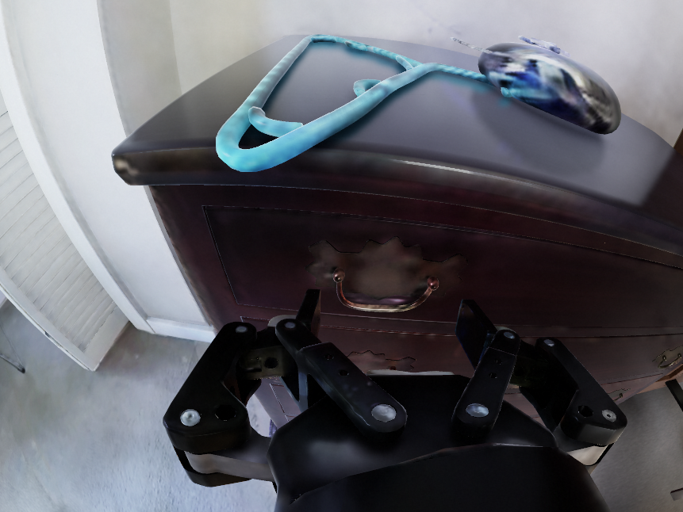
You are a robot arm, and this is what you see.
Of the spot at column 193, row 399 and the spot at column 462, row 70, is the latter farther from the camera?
Yes.
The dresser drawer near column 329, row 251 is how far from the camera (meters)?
0.186
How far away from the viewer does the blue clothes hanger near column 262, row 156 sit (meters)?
0.109
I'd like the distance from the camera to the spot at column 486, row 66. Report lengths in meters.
0.251
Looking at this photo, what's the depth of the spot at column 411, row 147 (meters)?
0.137
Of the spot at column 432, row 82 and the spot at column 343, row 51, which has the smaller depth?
spot at column 432, row 82
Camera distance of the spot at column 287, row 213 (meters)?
0.169
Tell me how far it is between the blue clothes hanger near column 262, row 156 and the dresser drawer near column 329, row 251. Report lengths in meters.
0.087
